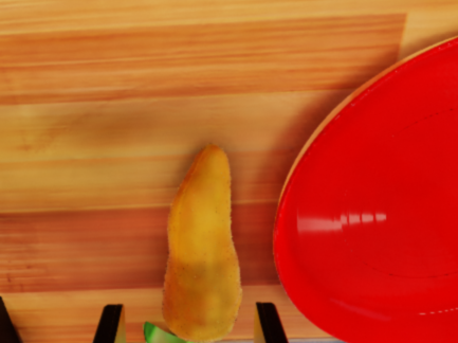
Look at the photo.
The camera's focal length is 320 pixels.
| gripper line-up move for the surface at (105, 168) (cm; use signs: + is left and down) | [4, -5] |
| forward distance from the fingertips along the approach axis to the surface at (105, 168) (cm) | 4 |
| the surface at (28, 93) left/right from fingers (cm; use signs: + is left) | 7 |
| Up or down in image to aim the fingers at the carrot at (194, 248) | up |
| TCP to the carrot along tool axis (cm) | 2 |
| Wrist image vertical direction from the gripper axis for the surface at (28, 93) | up |
